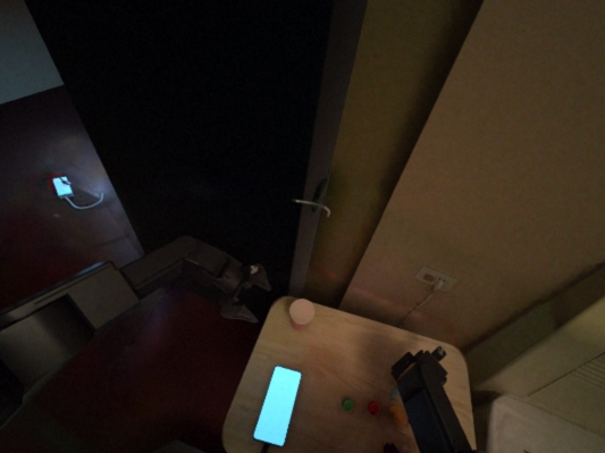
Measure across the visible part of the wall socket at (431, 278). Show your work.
Physical size ≈ 11.8 cm
Endpoints: (416, 272), (450, 287)
Size in the image = √((450 − 416)² + (287 − 272)²) = 37 px
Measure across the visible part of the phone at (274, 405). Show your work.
Physical size ≈ 7.2 cm
Endpoints: (263, 402), (292, 410)
Size in the image = √((292 − 263)² + (410 − 402)²) = 30 px
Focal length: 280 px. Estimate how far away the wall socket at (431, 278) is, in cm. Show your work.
Distance from the camera = focal length × physical size ÷ size in the image = 280 × 11.8 ÷ 37 = 89.3 cm
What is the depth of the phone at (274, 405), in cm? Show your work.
Distance from the camera = focal length × physical size ÷ size in the image = 280 × 7.2 ÷ 30 = 67.2 cm
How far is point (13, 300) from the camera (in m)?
1.343
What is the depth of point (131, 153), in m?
0.916
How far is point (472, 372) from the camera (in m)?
1.033
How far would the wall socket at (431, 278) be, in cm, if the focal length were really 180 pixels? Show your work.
Distance from the camera = focal length × physical size ÷ size in the image = 180 × 11.8 ÷ 37 = 57.4 cm
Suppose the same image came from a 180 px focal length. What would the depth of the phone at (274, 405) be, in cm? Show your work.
Distance from the camera = focal length × physical size ÷ size in the image = 180 × 7.2 ÷ 30 = 43.2 cm
